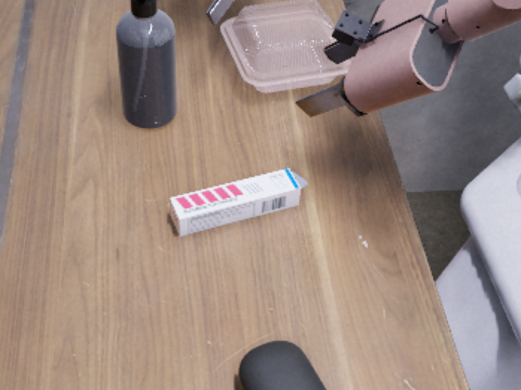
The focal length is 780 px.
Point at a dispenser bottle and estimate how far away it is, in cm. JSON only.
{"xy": [140, 106], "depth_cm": 95.9}
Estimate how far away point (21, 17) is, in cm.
116.3
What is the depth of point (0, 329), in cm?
76.9
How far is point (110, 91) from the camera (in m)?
1.041
